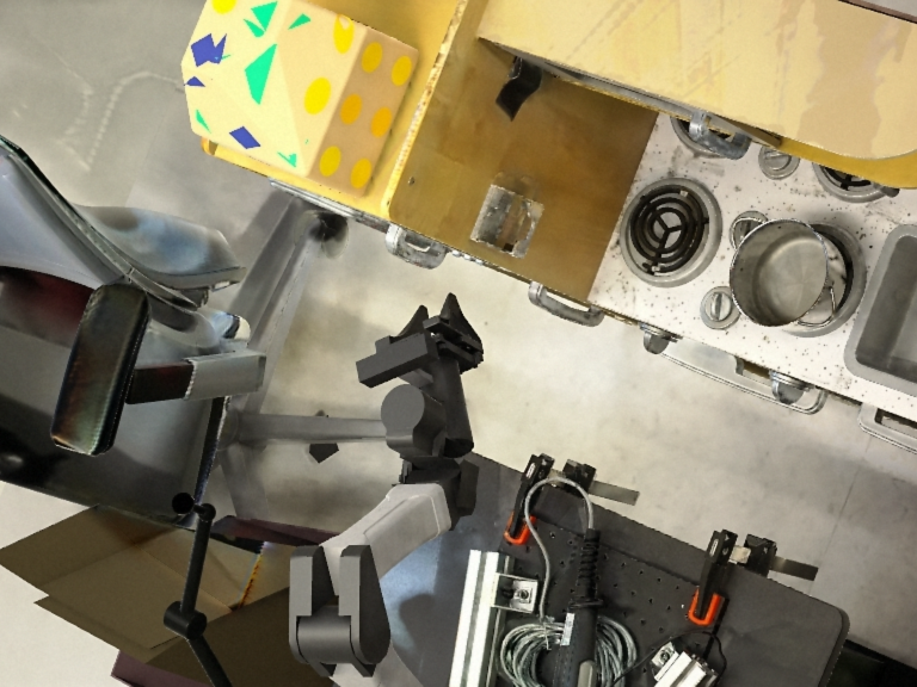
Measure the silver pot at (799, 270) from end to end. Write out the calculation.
Actual size: about 13.6 cm
Edge pixels: (729, 270), (846, 278)
Size in the image = sqrt((846 - 729)^2 + (278 - 270)^2) = 117 px
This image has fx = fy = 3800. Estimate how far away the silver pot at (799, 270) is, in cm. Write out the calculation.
Depth = focal length * actual size / size in the image = 3800 * 13.6 / 117 = 441.7 cm
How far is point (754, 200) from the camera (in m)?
4.500
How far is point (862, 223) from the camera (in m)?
4.415
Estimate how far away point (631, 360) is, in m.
5.209
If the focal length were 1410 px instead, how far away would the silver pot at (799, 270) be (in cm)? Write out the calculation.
Depth = focal length * actual size / size in the image = 1410 * 13.6 / 117 = 163.9 cm
